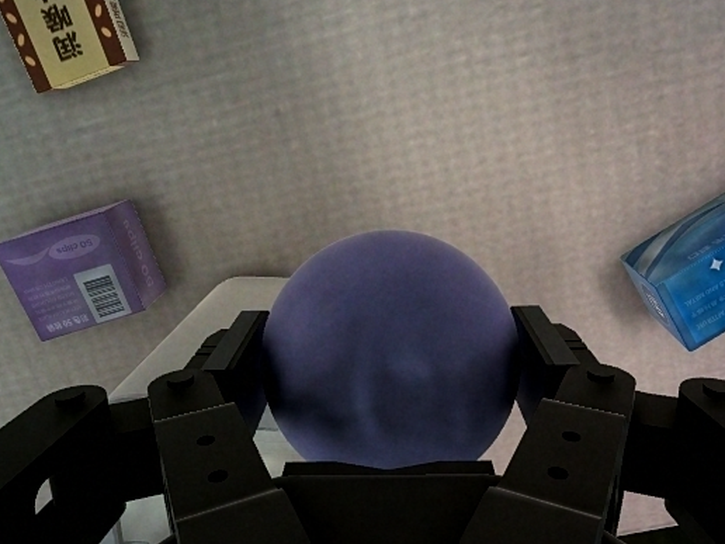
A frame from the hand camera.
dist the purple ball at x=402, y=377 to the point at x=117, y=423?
around 2.1 inches
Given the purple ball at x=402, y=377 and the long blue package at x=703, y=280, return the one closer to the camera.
the purple ball
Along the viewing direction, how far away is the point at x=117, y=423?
around 4.2 inches
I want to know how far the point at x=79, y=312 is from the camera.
around 14.1 inches
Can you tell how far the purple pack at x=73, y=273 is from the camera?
around 13.8 inches
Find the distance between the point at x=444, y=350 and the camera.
around 4.6 inches
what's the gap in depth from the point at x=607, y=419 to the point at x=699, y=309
around 9.1 inches
